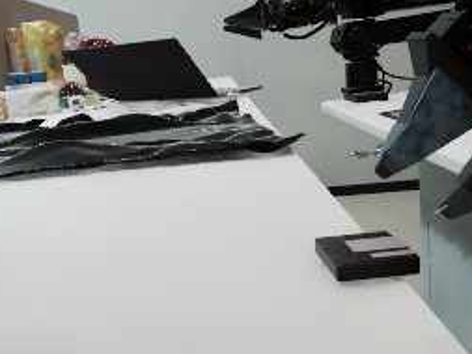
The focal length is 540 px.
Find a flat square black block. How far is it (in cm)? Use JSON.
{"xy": [338, 259], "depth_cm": 24.7}
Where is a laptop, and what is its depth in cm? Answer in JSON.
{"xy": [142, 71], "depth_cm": 131.8}
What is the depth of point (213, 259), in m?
0.29
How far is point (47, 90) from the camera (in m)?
1.42
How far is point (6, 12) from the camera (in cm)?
166.9
